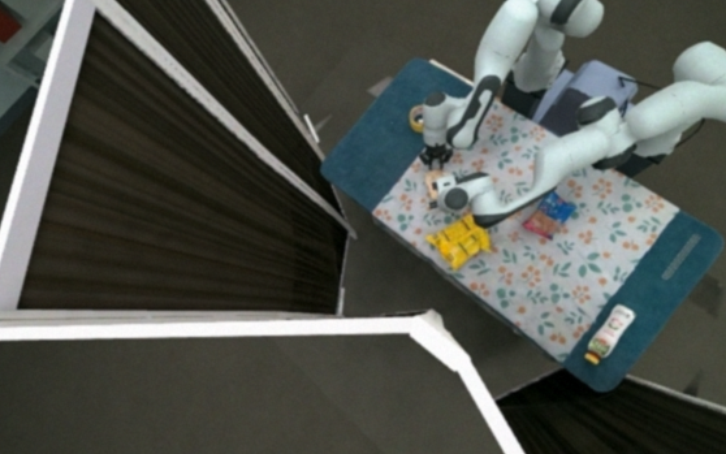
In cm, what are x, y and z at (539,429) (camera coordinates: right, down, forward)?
(61.6, 70.8, 112.0)

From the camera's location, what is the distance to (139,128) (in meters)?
0.608

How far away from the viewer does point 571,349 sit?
113.8 centimetres

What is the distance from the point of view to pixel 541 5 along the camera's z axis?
0.835 metres

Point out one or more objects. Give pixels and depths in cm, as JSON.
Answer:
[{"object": "yellow snack bag", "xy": [453, 249], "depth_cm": 123.9}, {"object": "white drink bottle", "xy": [622, 315], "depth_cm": 108.2}, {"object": "folding screen", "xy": [148, 211], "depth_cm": 62.1}]

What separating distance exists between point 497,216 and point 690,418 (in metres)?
0.686

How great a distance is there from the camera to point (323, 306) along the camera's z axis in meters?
1.634

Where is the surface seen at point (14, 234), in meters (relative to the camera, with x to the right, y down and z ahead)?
(-0.421, 0.011, 0.421)

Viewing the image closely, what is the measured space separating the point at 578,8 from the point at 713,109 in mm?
501

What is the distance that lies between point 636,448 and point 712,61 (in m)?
1.053

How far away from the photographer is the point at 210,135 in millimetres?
794

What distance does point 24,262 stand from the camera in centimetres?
42.9

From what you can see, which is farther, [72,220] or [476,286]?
[476,286]

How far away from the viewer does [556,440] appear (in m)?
1.005

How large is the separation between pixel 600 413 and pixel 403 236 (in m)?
0.877

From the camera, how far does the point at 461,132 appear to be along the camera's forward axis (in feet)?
3.455

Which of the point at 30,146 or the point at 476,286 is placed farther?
the point at 476,286
